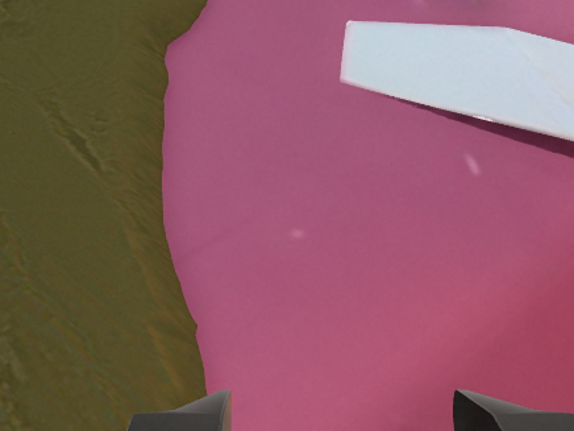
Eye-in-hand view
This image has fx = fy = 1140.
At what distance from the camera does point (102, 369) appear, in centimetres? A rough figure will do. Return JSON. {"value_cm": 32}
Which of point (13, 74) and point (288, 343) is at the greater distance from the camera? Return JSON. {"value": "point (13, 74)"}
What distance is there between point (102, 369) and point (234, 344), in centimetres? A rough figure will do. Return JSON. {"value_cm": 4}
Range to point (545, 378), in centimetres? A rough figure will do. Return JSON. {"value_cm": 33}
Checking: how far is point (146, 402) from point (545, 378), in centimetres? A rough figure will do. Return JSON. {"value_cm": 11}
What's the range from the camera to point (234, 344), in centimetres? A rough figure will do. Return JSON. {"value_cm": 34}
